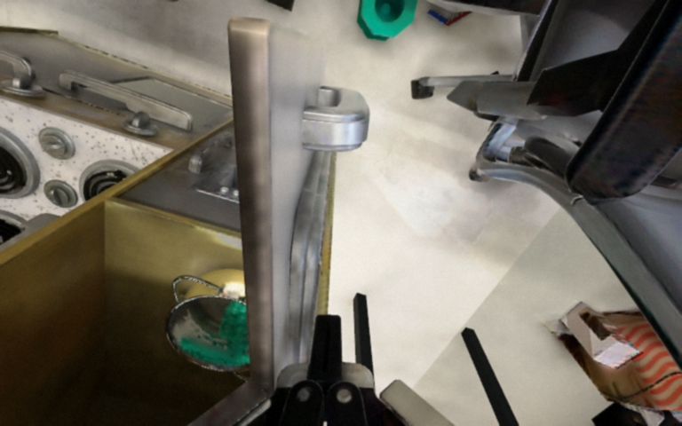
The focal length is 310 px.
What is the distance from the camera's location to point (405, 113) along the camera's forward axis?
1030 mm

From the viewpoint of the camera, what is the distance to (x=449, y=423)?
90 mm

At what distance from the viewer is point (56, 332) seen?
0.34 metres

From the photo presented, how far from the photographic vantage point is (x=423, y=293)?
138.5 centimetres

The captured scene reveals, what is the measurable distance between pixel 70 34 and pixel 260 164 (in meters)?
1.27

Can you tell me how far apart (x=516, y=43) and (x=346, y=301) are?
114.5cm

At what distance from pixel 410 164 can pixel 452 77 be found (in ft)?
1.04

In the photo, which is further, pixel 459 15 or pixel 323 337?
pixel 459 15

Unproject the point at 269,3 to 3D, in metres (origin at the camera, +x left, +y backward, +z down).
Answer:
(0.206, -0.892, -0.604)

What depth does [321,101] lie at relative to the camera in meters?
0.22

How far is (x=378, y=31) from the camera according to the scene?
0.74 metres

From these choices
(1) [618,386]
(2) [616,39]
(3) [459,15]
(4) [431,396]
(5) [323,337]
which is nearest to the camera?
(5) [323,337]

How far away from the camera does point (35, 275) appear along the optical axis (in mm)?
285

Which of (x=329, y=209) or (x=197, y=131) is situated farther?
(x=197, y=131)

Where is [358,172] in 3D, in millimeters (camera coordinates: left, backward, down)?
(-63, -1127, -147)

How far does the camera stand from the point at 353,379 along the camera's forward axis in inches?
4.50

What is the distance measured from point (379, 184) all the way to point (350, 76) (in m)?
0.38

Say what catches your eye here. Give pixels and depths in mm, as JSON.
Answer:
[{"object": "white carton", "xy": [614, 351], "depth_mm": 1234}, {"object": "door", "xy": [284, 177], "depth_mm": 101}, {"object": "hob knob", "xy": [58, 146], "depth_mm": 493}]
